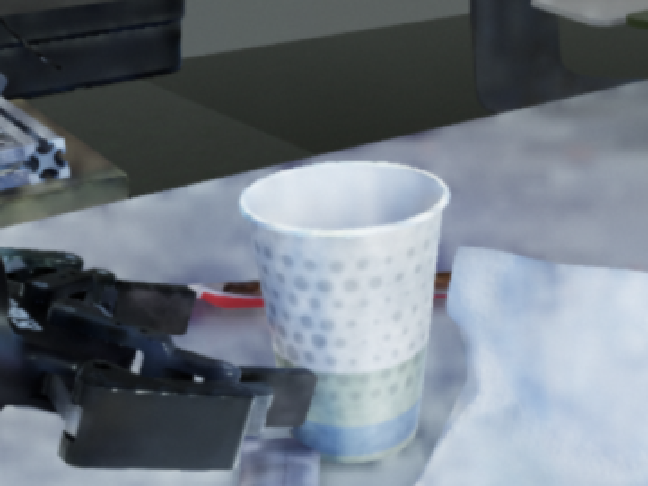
- From the camera, how far is the paper cup @ x=365, y=219?
- 17.8 in
- Camera-to-spot at x=480, y=284 range?
- 17.0 in
- Work out whether the spot at x=419, y=151 or the spot at x=368, y=431 is the more distant one.
- The spot at x=419, y=151
- Estimate, in the real 3D scene, the distance from the paper cup @ x=365, y=219 to the spot at x=29, y=230.
- 13.6 in
- How far is the spot at x=368, y=431 away from the spot at x=480, y=284?
- 3.2 in
- What distance is the spot at x=29, y=230 from the camera at?
- 27.9 in
- The spot at x=277, y=443 is less than 30 in from camera, true? Reply YES or NO.
- YES
